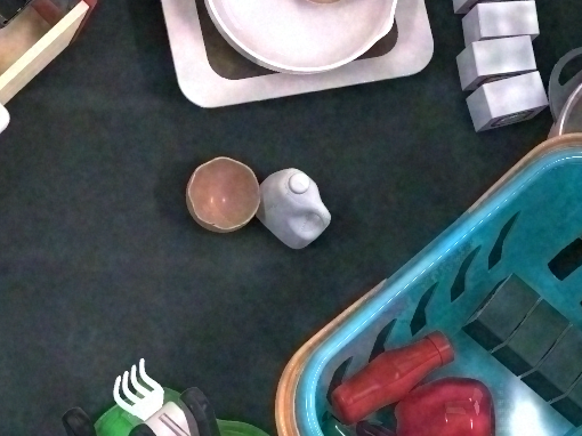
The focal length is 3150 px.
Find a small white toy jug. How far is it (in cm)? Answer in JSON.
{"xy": [289, 196], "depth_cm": 176.7}
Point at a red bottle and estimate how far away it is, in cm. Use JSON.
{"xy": [391, 372], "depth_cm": 177.0}
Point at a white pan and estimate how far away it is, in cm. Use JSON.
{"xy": [265, 37], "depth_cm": 181.4}
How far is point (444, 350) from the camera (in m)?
1.783
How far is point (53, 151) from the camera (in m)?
1.818
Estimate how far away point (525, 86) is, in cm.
182.8
